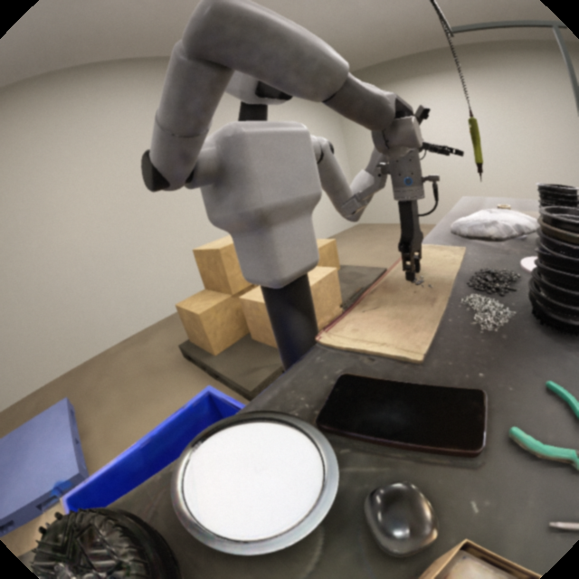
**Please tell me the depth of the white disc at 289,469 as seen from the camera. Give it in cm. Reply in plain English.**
The distance between the lens and the white disc at 289,469 is 16.9 cm.

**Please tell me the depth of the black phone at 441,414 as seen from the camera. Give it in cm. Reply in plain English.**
The distance between the lens and the black phone at 441,414 is 19.7 cm.

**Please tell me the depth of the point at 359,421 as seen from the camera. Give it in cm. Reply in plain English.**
The distance between the lens and the point at 359,421 is 22.2 cm.

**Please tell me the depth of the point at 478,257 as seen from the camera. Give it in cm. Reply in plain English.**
The distance between the lens and the point at 478,257 is 52.0 cm.

